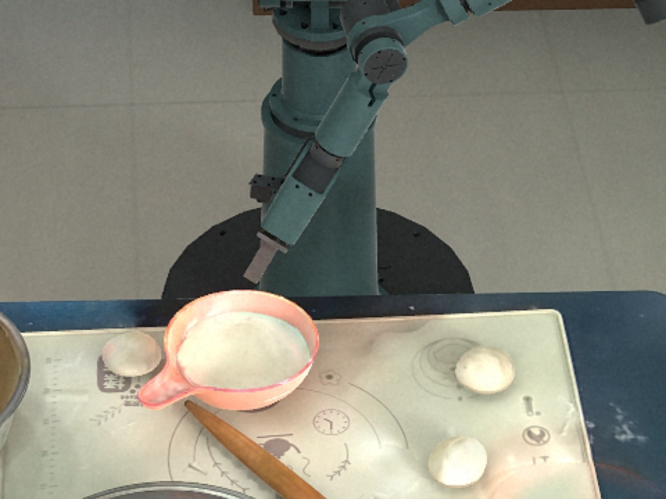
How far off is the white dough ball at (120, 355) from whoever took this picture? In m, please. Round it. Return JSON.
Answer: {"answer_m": 2.6}
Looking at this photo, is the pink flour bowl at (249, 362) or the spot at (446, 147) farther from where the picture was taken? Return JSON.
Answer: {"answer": "spot at (446, 147)"}
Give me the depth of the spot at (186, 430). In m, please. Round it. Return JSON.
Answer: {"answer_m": 2.5}
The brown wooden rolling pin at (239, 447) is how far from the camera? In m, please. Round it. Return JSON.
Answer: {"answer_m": 2.5}
